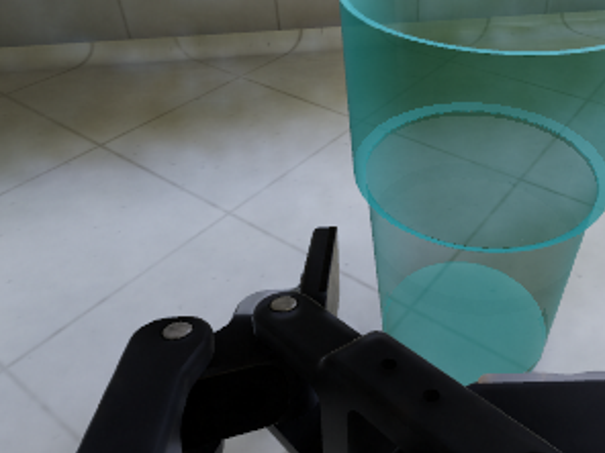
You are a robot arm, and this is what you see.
Prompt: Could you estimate how far point [585, 266] is from the camera?
Response: 0.243m

Prompt: Could you estimate how far the teal cup near [479, 219] is from the camera?
Response: 0.140m

Prompt: Could you estimate how far point [315, 117] is from the camera?
Response: 0.362m

Prompt: Could you estimate how far point [260, 280] is from the camera?
Response: 0.261m

Prompt: Could you estimate how far point [240, 213] is from the camera?
Response: 0.297m

Prompt: Could you estimate how far point [585, 380] is from the camera?
Response: 0.091m

Prompt: Does point [448, 421] fall at a range of less than 0.037m from the camera? (yes/no)
Response: no

Prompt: What's the camera's distance to point [262, 329]?
Response: 0.110m

